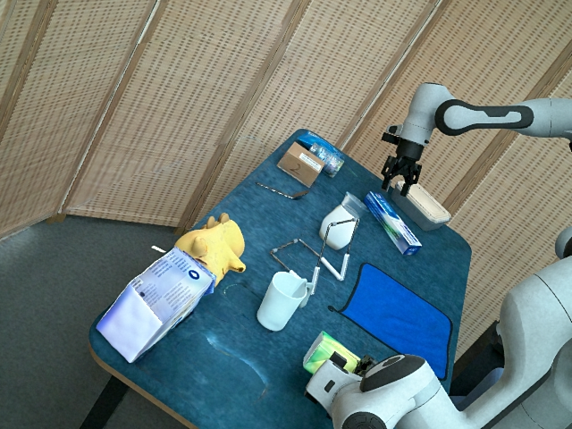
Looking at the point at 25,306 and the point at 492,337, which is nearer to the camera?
the point at 492,337

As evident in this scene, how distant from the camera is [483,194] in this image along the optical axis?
9.322 feet

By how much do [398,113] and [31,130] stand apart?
1387 millimetres

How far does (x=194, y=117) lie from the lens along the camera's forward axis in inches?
102.45

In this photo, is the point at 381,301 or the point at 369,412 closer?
the point at 369,412

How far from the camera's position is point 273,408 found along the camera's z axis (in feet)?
4.502

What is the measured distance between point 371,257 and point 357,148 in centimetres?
101.2

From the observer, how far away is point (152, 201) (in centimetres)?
279.9

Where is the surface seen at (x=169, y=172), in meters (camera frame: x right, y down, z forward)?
(-0.432, -0.154, 2.734)

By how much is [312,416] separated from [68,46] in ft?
3.940

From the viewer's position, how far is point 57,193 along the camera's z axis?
2.531 m

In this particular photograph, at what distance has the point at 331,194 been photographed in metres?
2.199

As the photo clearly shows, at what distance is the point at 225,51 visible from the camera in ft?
8.081

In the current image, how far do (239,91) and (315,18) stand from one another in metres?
0.366

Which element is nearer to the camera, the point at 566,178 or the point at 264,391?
the point at 264,391

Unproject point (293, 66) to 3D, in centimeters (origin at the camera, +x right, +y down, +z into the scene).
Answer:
(2.7, -52.6, 262.3)

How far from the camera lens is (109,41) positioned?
2153mm
